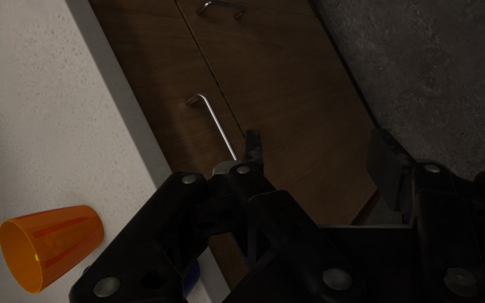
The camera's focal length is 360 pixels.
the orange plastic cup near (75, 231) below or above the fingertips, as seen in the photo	below
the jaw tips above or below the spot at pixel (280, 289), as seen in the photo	above
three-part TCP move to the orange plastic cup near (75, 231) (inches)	left: 8.2, down: 6.4, forward: 5.3
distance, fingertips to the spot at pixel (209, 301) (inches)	8.9
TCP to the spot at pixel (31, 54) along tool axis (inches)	9.7
